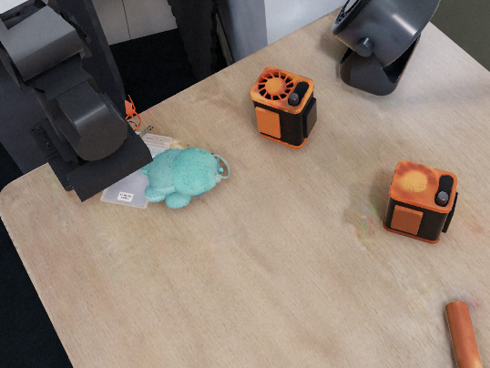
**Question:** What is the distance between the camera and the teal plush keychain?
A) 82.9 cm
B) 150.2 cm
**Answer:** A

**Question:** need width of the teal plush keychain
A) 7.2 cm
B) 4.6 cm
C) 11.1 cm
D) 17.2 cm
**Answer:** C

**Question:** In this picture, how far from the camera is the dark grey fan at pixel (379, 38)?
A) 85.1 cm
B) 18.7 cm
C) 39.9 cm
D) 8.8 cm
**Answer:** A

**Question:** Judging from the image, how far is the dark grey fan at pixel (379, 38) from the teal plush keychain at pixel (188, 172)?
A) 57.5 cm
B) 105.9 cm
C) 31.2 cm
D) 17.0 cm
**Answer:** C

